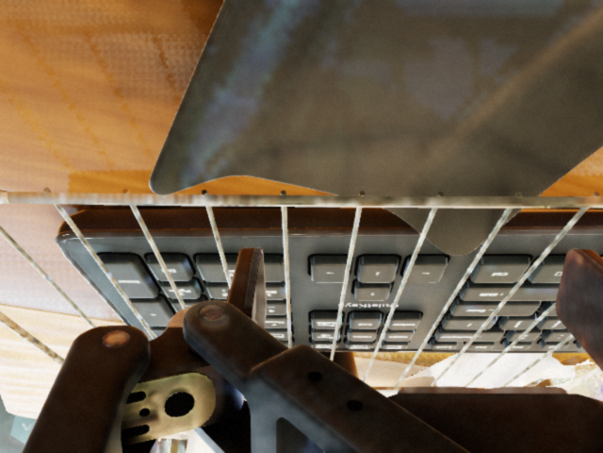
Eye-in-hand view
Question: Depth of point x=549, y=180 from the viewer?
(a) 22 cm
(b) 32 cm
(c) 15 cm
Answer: c

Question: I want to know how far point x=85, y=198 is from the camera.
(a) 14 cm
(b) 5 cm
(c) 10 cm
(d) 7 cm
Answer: a

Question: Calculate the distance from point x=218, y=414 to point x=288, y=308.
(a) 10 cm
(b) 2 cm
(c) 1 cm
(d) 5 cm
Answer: a

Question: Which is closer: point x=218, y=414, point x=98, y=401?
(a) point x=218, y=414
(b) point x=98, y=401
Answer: b

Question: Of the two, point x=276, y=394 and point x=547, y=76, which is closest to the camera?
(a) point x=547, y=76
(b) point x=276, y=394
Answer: b

